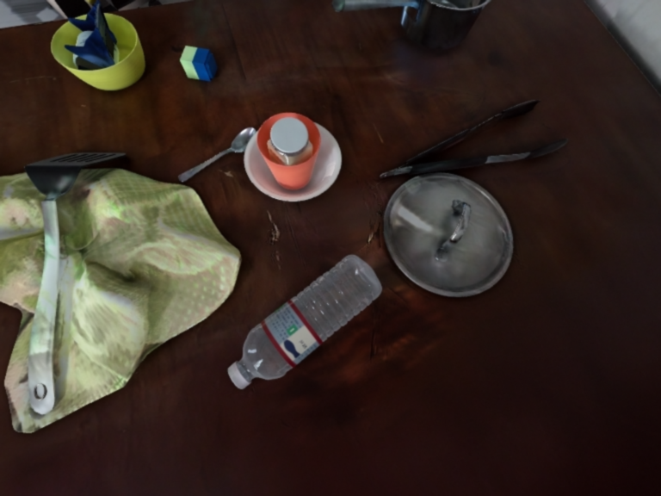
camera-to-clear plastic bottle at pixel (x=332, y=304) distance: 31.2 cm.
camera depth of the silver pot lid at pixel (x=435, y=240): 40.1 cm.
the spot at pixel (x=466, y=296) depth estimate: 39.2 cm.
